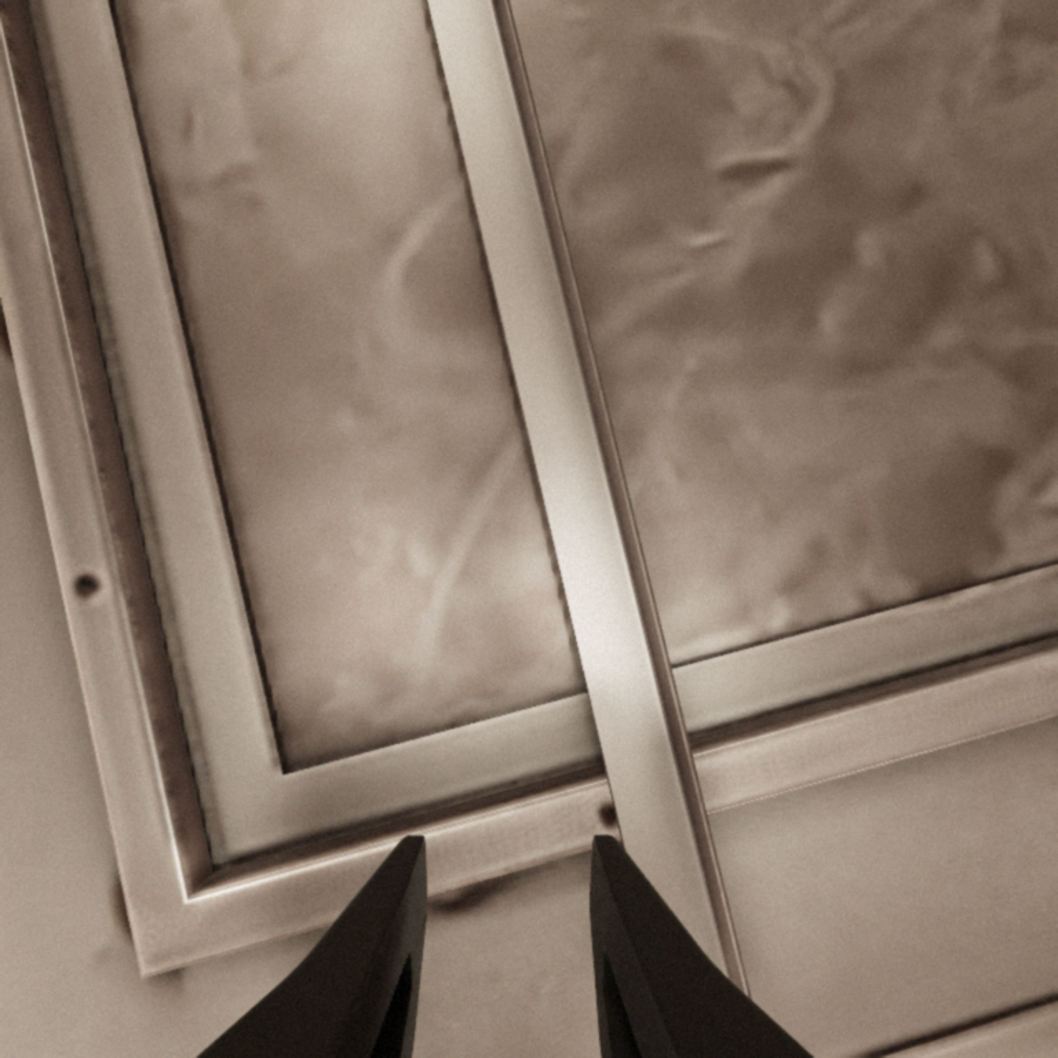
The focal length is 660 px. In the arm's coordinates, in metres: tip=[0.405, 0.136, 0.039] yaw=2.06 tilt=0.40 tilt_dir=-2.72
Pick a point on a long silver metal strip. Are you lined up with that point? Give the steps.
Long silver metal strip: pixel (605, 604)
Spot straight below the gripper: (504, 739)
Offset right in the image ≈ 0.026 m
Offset up in the image ≈ 0.037 m
Image right, in the arm's axes = (cos(yaw), sin(yaw)) = (cos(2.06), sin(2.06)) = (-0.470, 0.883)
Image up, in the arm's axes = (-sin(yaw), cos(yaw)) = (-0.883, -0.470)
Move = offset right × image right + offset up × image up = 0.026 × (-0.470, 0.883) + 0.037 × (-0.883, -0.470) = (-0.045, 0.006) m
Target = tip + move = (0.405, 0.136) + (-0.045, 0.006) = (0.360, 0.142) m
Distance to move = √((-0.045)² + 0.006²) = 0.045 m
Lined up (within 0.02 m)? 0.045 ≥ 0.02, so no
